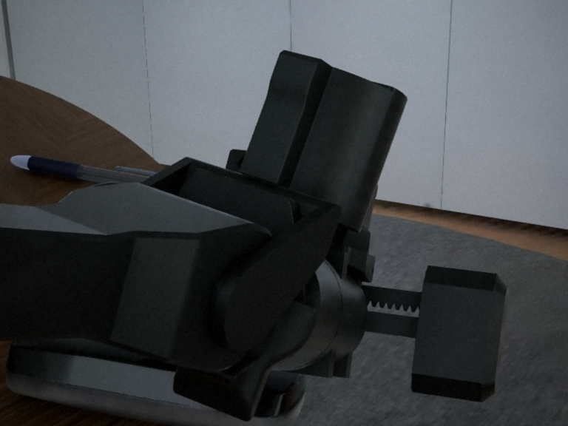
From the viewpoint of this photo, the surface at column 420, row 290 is 67.0 inches away.
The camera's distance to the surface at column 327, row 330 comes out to 20.8 inches.
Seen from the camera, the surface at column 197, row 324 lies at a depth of 17.2 inches.
